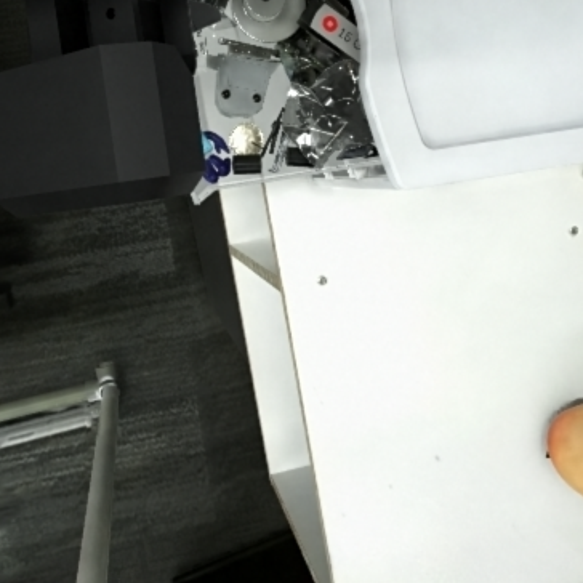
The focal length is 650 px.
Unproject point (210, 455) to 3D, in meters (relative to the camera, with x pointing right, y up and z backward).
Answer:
(-0.179, -0.336, -1.436)

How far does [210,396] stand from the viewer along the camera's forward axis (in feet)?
4.640

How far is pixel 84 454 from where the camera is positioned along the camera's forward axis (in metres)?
1.371

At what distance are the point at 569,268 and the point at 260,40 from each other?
0.351 m

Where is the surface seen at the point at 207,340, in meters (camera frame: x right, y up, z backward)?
(-0.183, -0.096, -1.392)

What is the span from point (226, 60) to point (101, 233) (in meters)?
0.998

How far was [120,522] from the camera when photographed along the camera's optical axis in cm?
141.4

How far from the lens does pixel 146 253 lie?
133.0 cm

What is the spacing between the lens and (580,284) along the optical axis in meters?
0.593

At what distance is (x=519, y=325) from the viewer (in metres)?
0.587

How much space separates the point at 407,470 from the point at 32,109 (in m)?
0.493

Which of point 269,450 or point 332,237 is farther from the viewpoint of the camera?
point 269,450

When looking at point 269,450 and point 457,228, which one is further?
point 269,450

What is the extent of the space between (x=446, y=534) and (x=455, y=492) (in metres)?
0.035

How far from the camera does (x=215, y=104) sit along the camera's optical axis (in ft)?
1.249

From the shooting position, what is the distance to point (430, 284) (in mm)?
562
